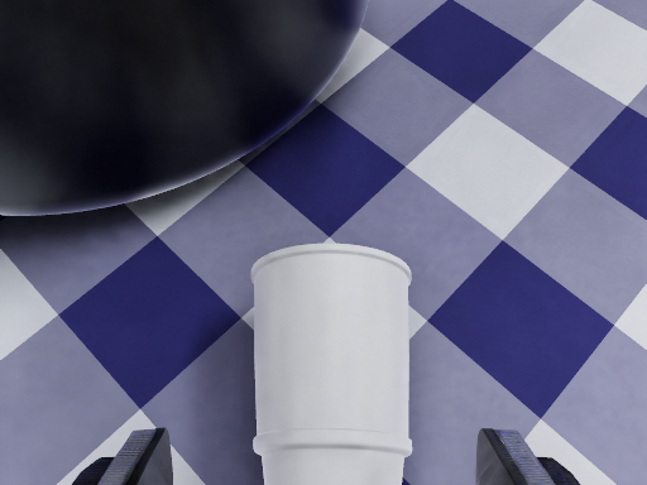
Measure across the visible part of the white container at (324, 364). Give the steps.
Real span ≈ 4.0 cm
Opposite edges: (255, 364), (409, 364)
Apparent span = 409 - 255 = 154 px
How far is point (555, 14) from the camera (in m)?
0.25
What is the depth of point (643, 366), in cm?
17.9
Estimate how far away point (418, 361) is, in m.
0.18
